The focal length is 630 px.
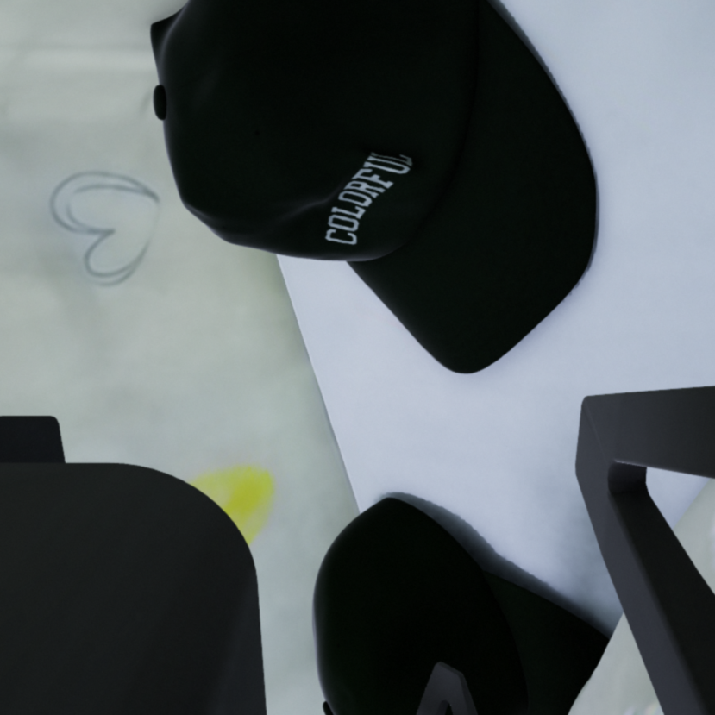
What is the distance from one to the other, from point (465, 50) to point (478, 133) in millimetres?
36

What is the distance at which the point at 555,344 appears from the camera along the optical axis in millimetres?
324

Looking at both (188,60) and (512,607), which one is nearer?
(188,60)

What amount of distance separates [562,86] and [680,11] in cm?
5.3

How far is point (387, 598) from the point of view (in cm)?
41.4

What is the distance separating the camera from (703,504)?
0.249 m

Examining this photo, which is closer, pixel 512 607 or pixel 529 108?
pixel 529 108

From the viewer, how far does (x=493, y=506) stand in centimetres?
40.9

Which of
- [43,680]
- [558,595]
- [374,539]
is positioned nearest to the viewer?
[43,680]

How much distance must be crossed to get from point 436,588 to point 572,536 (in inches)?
3.87

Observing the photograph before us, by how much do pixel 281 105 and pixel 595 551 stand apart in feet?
0.945

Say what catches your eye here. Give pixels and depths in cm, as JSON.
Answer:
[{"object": "black cap", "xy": [452, 163], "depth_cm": 30.6}]

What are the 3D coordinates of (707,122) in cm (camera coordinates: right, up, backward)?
(13.2, 8.8, -23.5)

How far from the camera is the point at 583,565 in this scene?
36.6 cm

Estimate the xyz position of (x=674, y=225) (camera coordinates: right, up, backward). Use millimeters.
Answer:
(131, 54, -257)

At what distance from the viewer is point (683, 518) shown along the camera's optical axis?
26.2cm

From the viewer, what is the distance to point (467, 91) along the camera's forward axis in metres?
0.288

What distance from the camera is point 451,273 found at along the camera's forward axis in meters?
0.336
